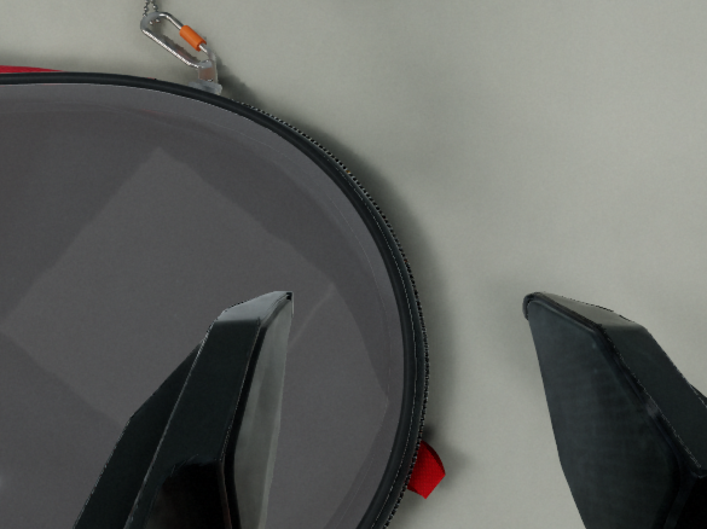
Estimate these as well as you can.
[request] If you measured straight from the spot at pixel (619, 167) to the spot at pixel (368, 174) with a ruler, what would you get?
[reply] 88 millimeters.
[request] how far between the spot at pixel (591, 191) and the spot at pixel (538, 48)
[reply] 56 millimeters.
[request] What is the distance between the camera and the spot at pixel (591, 191)?
[reply] 192 millimeters.
[request] Could you estimate how far the spot at pixel (17, 21) is from the camera?
[reply] 207 millimeters.
[request] How far is the spot at pixel (368, 174) from me, looking through this camera?
[reply] 194 millimeters.
[request] Am I right that the spot at pixel (543, 405) is closer to the camera than the spot at pixel (600, 333), or not? True or false?
[reply] False.
[request] From this vantage point, how far off is the spot at pixel (619, 167)?
[reply] 194 millimeters.
[request] Give me the range from the camera to the spot at pixel (538, 48).
[reply] 202 millimeters.
